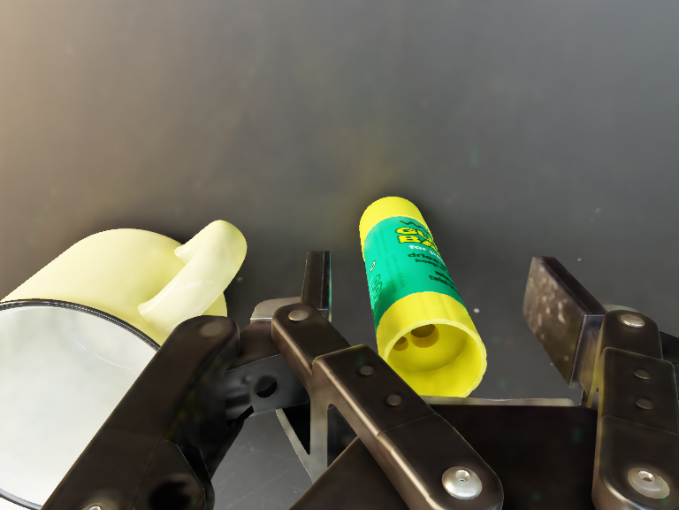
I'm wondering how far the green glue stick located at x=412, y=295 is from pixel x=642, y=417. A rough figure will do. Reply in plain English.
roughly 8 cm
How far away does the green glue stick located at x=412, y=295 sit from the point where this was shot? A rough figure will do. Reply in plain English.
Looks like 16 cm.
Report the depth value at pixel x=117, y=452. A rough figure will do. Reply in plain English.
I'd estimate 8 cm.
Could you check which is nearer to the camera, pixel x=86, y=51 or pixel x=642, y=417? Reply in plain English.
That would be pixel x=642, y=417.
